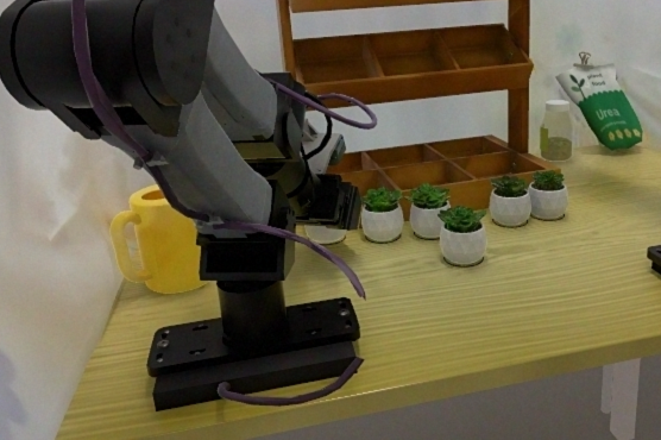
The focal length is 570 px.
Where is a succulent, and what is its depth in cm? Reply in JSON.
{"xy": [505, 194], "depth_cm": 83.1}
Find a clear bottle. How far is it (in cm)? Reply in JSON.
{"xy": [558, 145], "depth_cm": 110.9}
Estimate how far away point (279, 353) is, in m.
0.54
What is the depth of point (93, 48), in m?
0.30
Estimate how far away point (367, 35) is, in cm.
96.0
